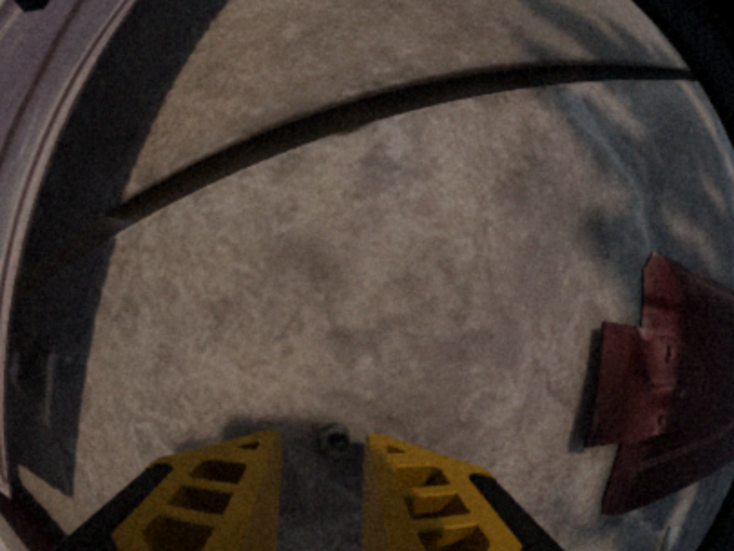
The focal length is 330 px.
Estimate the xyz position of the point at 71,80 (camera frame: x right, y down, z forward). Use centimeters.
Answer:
(-7.7, -5.7, 5.4)

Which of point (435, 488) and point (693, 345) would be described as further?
point (693, 345)

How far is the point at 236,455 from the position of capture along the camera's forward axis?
63 millimetres

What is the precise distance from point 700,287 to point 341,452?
20.3 cm

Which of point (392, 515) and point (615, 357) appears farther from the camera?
point (615, 357)

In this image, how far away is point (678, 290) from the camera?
11.8 centimetres

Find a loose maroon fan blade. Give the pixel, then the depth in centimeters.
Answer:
(678, 377), 11.0 centimeters

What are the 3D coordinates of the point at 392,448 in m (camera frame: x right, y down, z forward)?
(0.007, 0.043, 0.076)

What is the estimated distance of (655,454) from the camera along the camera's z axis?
10.7cm

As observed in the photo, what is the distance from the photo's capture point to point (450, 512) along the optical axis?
5.3 cm

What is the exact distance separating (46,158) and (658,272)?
0.751 ft

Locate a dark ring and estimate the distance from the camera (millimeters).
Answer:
(321,434), 93 millimeters

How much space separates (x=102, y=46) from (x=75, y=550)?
0.373 ft

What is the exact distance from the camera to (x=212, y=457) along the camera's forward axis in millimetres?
60

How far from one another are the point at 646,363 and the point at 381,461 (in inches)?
4.93

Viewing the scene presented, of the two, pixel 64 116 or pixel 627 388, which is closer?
pixel 64 116

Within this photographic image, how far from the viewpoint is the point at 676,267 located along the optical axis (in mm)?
119

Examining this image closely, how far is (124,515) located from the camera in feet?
0.108

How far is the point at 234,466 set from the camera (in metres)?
0.061
